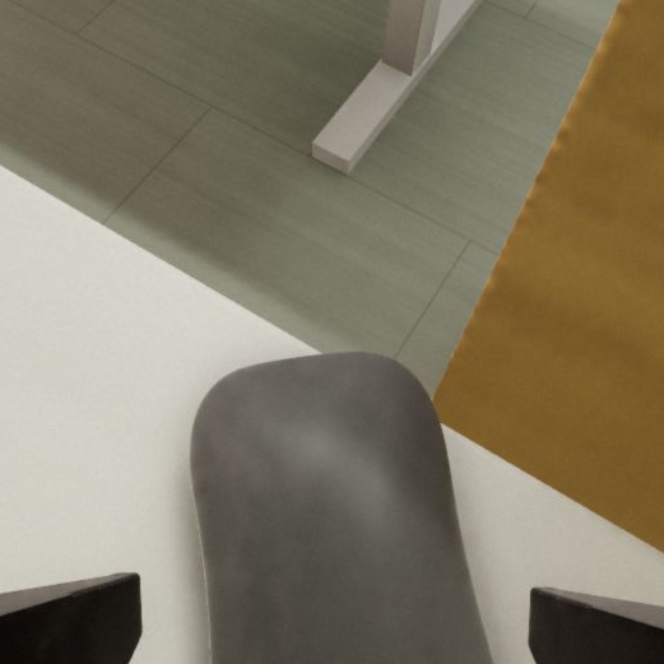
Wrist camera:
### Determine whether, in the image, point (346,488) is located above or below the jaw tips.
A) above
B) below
A) above

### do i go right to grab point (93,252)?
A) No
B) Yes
A) No

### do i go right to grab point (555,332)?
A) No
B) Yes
B) Yes

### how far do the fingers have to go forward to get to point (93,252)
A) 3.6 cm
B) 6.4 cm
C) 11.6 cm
C) 11.6 cm

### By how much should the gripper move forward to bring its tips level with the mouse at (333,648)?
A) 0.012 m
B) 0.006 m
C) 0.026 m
C) 0.026 m

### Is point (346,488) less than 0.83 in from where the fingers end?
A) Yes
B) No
B) No

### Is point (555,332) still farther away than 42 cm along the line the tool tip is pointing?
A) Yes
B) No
B) No

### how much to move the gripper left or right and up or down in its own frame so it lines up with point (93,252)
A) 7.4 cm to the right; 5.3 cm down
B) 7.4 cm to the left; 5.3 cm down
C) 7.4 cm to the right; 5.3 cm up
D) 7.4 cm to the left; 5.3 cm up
D) 7.4 cm to the left; 5.3 cm up

